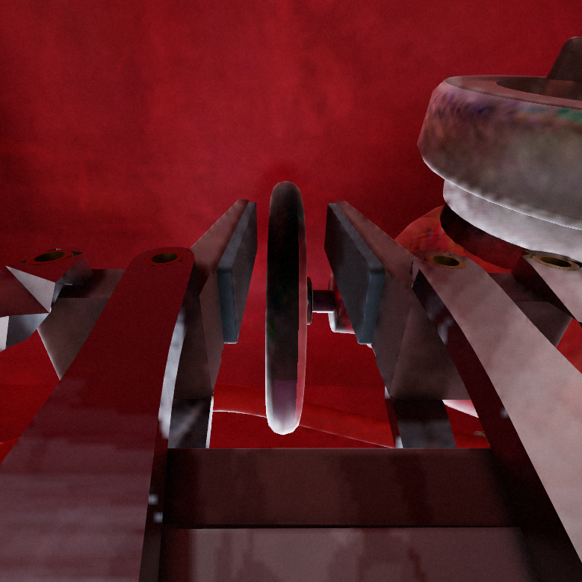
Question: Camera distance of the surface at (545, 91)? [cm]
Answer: 11.1 cm.

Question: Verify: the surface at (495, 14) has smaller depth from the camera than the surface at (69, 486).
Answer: No.

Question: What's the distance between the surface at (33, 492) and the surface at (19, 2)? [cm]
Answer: 26.8 cm.

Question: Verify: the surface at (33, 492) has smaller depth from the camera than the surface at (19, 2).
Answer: Yes.

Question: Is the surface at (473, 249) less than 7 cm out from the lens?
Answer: No.

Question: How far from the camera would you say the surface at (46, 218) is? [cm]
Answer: 23.1 cm.

